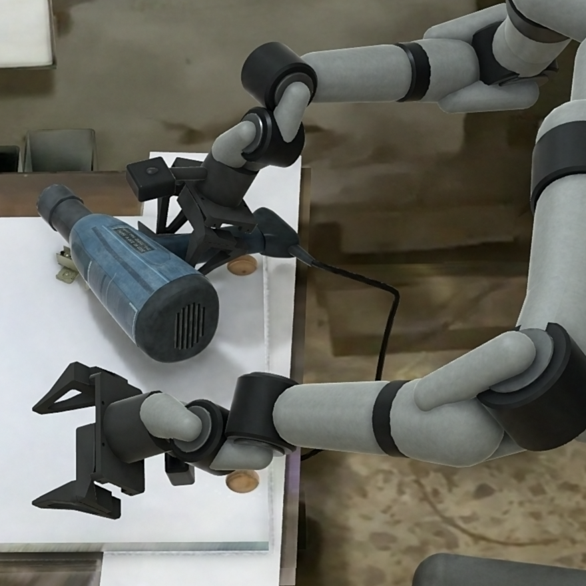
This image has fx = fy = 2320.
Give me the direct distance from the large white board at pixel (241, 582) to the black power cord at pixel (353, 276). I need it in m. 0.39 meters
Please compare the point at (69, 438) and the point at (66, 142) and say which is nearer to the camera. The point at (69, 438)
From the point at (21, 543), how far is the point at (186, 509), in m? 0.17 meters
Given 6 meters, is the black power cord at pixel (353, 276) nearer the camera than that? Yes
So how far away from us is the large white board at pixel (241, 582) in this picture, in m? 2.33 meters
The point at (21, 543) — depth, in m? 2.34 meters
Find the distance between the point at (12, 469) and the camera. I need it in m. 2.41 meters
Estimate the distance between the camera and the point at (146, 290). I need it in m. 2.40 meters
